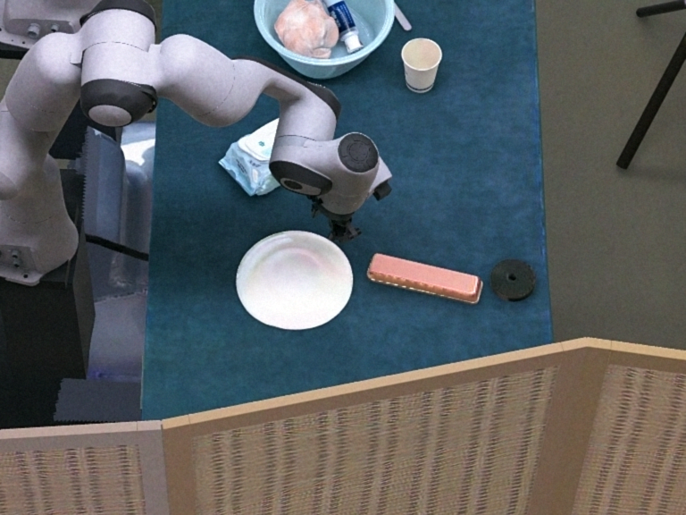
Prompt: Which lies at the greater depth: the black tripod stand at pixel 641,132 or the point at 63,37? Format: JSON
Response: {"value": "black tripod stand at pixel 641,132"}

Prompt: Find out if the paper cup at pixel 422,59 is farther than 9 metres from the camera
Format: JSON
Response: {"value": false}

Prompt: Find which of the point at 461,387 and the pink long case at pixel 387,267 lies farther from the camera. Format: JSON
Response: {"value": "pink long case at pixel 387,267"}

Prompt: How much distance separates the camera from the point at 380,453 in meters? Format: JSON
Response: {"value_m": 3.50}

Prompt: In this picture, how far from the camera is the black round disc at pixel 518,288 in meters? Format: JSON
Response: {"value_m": 4.51}

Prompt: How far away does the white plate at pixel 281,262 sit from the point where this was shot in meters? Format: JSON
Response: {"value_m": 4.53}

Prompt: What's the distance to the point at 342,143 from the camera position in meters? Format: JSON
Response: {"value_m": 4.18}

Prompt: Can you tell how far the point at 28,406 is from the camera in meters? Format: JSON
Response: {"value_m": 5.02}

